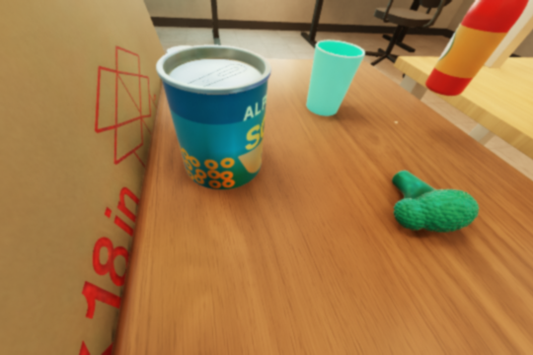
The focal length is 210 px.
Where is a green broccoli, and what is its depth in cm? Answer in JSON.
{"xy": [439, 207], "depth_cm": 13.4}
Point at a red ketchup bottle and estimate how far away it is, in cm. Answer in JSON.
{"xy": [474, 37], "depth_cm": 16.5}
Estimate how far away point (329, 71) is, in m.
0.21
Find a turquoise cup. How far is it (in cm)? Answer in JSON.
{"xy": [324, 86], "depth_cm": 22.0}
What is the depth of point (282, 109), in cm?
24.9
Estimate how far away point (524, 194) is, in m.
0.18
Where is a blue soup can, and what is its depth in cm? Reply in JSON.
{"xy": [235, 133], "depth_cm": 12.8}
